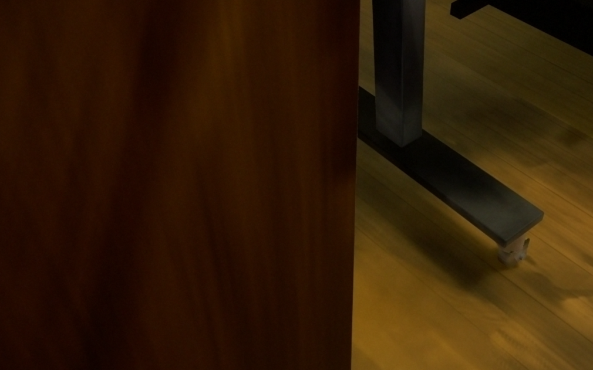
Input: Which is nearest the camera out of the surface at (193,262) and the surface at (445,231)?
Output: I'd say the surface at (193,262).
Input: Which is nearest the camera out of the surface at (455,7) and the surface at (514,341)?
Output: I'd say the surface at (514,341).
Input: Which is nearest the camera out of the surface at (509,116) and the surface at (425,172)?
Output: I'd say the surface at (425,172).
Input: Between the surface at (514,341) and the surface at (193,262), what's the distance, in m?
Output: Roughly 0.806 metres.
